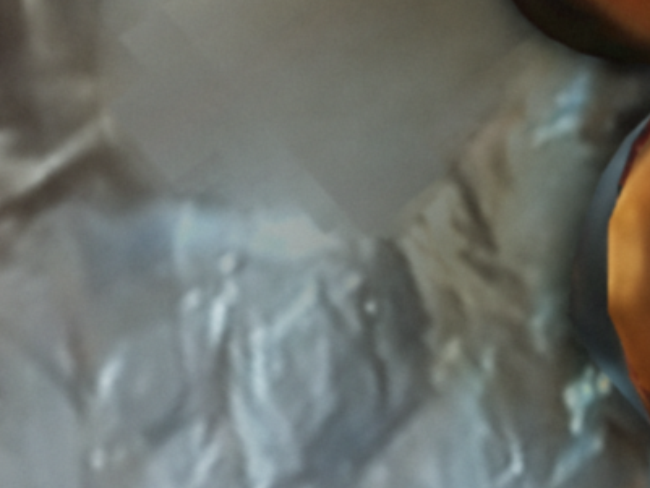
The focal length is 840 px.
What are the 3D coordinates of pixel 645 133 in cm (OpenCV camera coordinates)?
(5.8, -2.0, 15.4)

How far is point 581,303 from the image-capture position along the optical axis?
0.157m

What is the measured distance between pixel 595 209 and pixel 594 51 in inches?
1.45

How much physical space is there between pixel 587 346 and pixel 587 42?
0.207ft

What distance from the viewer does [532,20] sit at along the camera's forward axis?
0.178 meters

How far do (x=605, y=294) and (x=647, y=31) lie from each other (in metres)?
0.057

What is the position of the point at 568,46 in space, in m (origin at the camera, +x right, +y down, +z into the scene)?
(0.051, -0.041, 0.177)

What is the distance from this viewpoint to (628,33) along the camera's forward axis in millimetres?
170

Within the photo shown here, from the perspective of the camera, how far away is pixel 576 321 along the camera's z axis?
0.158 m

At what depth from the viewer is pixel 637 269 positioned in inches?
5.50

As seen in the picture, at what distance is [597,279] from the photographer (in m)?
0.152

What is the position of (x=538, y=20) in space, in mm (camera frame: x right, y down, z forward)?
(45, -47, 177)

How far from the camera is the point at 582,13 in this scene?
171 mm

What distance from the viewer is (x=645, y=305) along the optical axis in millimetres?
138

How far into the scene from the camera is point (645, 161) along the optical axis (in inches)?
5.78
